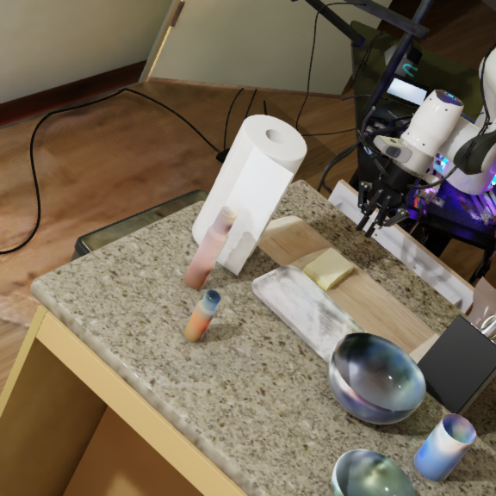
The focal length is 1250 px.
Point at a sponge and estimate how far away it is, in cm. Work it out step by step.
Pixel: (329, 275)
Edges: (316, 258), (341, 279)
Size in the image = √((341 − 316)² + (279 − 258)²) = 33 px
True size ≈ 7.1 cm
Distance = focal length × true size / size in the image = 1250 × 7.1 / 33 = 268.9 cm
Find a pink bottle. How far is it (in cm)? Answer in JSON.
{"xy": [211, 250], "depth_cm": 234.1}
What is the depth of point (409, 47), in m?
3.74
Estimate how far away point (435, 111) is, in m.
2.67
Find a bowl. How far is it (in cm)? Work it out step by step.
Pixel: (393, 396)
Edges: (336, 341), (409, 414)
Size in the image = √((409 − 336)² + (414 − 341)²) = 103 px
True size ≈ 19.7 cm
Distance = focal length × true size / size in the image = 1250 × 19.7 / 103 = 239.1 cm
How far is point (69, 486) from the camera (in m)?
3.05
